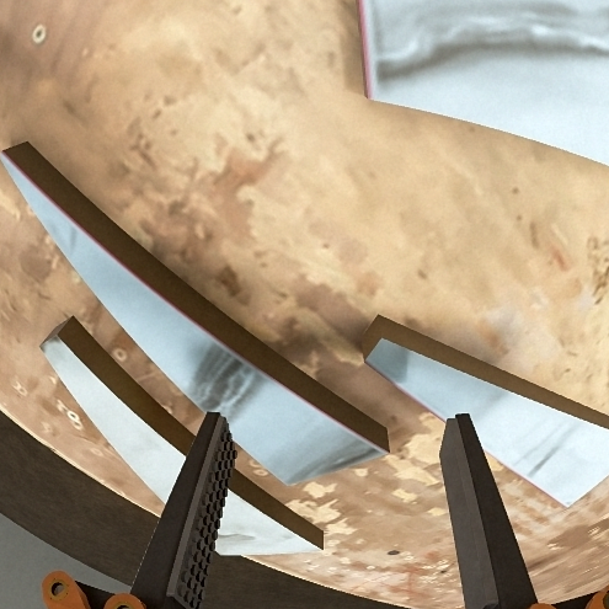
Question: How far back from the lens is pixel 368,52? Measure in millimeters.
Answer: 100 mm

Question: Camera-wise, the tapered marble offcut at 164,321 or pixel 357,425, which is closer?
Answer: the tapered marble offcut at 164,321

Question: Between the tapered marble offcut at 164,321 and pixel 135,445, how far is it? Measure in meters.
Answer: 0.092 m

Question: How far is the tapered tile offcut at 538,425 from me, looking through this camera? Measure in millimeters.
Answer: 177 mm

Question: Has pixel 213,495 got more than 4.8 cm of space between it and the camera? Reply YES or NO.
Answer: YES

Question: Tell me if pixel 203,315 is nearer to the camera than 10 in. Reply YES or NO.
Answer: YES

